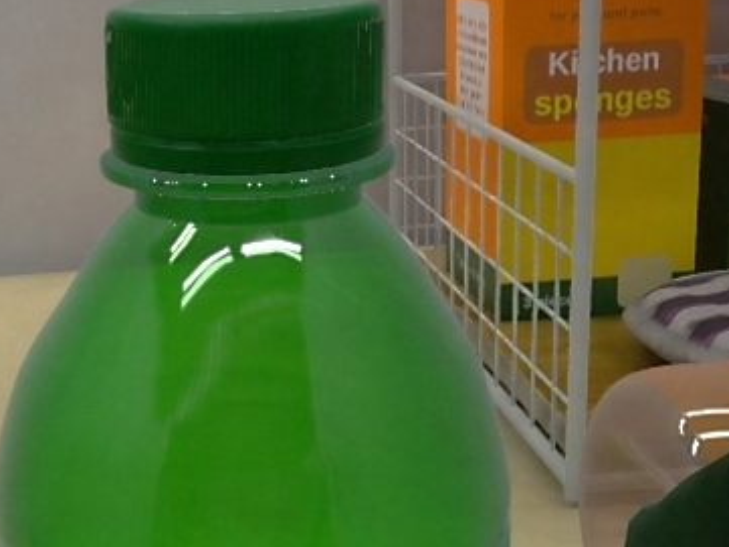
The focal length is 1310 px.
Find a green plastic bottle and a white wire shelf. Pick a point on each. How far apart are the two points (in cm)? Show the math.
Green plastic bottle: at (150, 505), depth ~ 12.6 cm
White wire shelf: at (560, 364), depth ~ 39.1 cm
Difference across the image ~ 11.5 cm
Depth difference = 39.1 - 12.6 = 26.5 cm
Straight-line distance = sqrt(difference across the image**2 + depth difference**2) = sqrt(11.5**2 + 26.5**2) = 28.9 cm
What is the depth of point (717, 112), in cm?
44.7
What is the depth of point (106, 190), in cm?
55.2
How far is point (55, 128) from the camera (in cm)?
54.3
